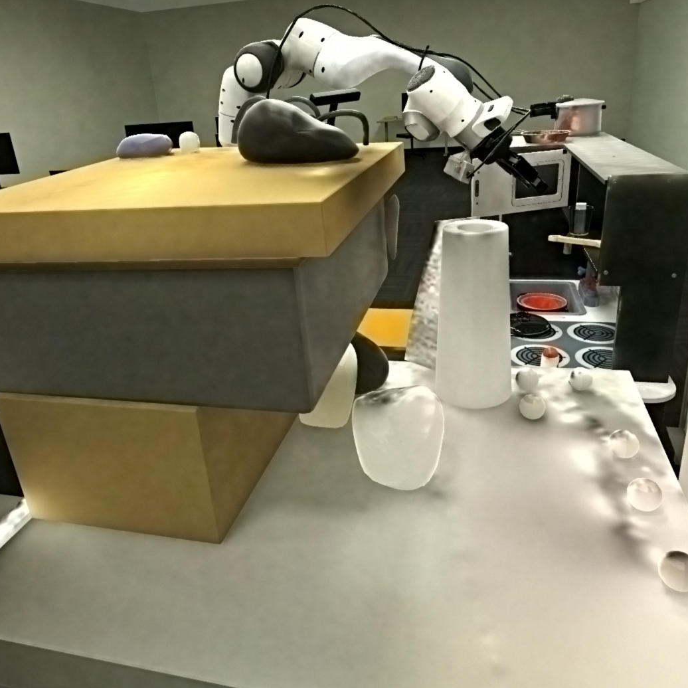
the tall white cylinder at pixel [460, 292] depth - 59.3 cm
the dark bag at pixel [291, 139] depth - 48.0 cm
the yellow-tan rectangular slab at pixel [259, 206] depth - 35.2 cm
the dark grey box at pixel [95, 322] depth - 41.9 cm
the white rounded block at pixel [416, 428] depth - 49.5 cm
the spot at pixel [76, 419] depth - 45.9 cm
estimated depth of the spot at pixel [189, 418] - 43.0 cm
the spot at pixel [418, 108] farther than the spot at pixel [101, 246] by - 77.5 cm
